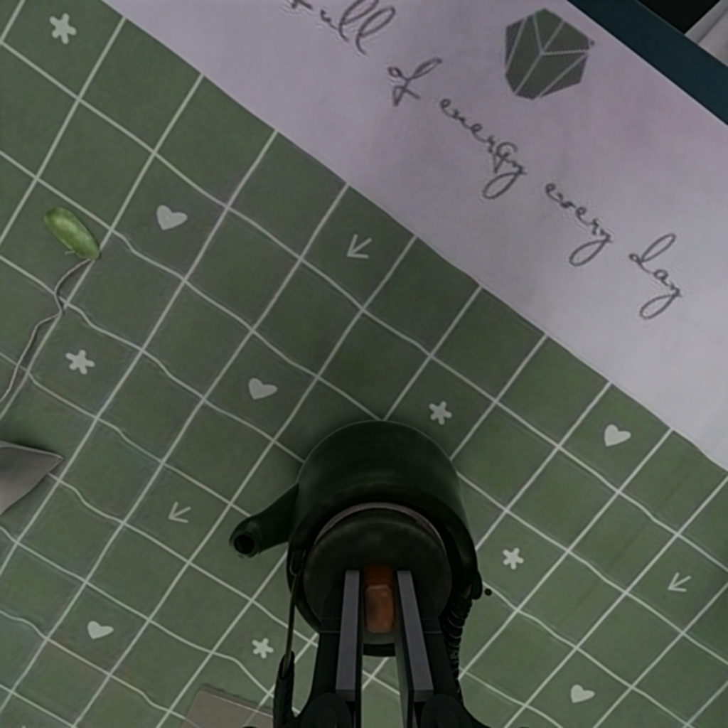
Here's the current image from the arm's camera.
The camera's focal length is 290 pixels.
Compute the depth of pixel (601, 558) in camera coordinates. No need to be exact. Approximately 18 cm.
Estimate how far the dark green pot at (333, 478) lies from pixel (4, 220) in the physical scene. No need to be exact. 23 cm
What distance separates the dark green pot at (333, 478) from the camera? No need to be exact. The depth is 12 cm.
How far does the camera sit from pixel (76, 193)? No need to be exact. 16 cm.
Say the depth of pixel (584, 55). No need to be exact. Roughly 15 cm from the viewpoint.
What's the depth of pixel (4, 220) in this frame? No need to be exact. 16 cm.
